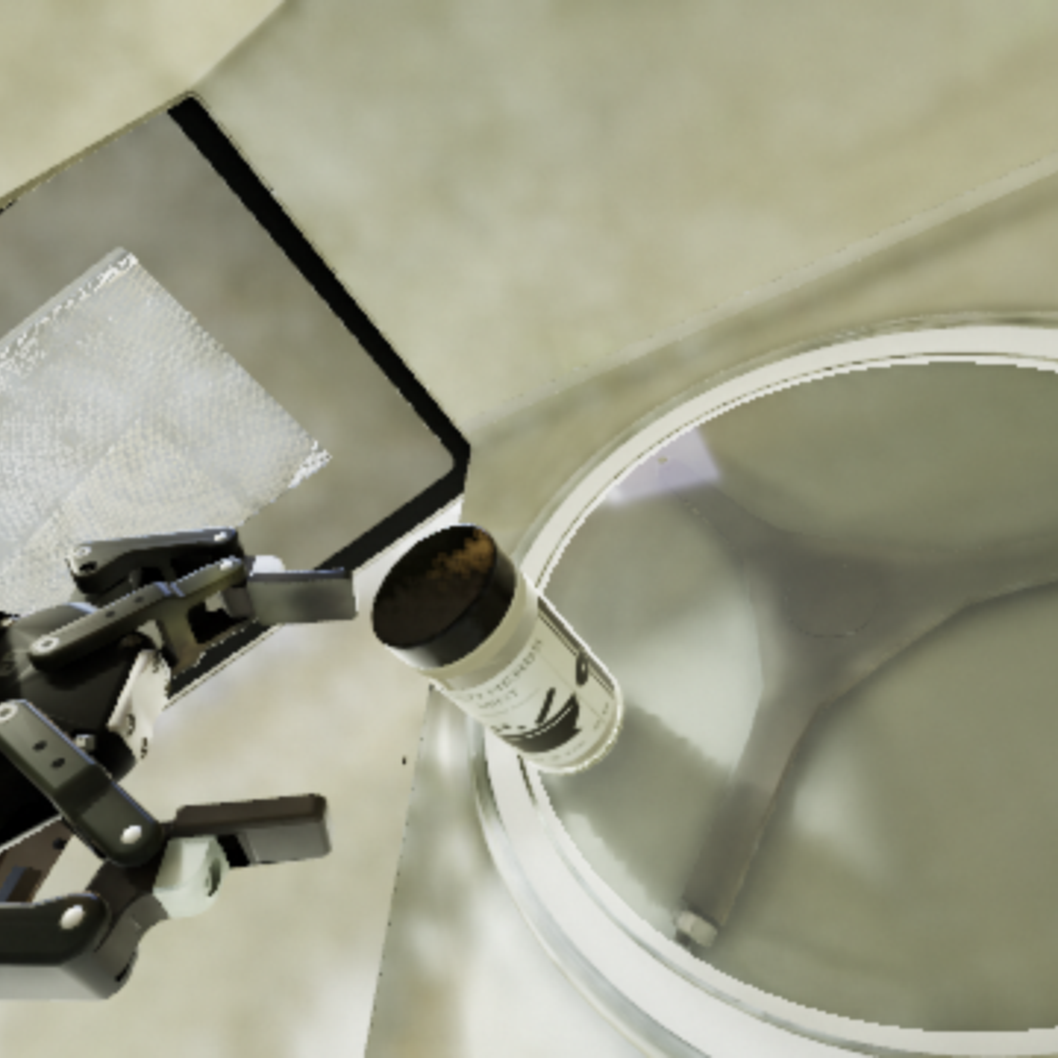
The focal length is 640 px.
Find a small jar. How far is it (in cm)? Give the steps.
Position in the image: (542, 689)
Opposite edges: (491, 731), (581, 639)
Apparent size = sqrt((581 - 491)^2 + (731 - 639)^2) = 129 px
Physical size ≈ 4.1 cm
Depth = focal length * physical size / apparent size = 640 * 4.1 / 129 = 20.3 cm
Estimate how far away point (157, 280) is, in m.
0.32
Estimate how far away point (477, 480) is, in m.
0.38
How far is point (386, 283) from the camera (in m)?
0.33
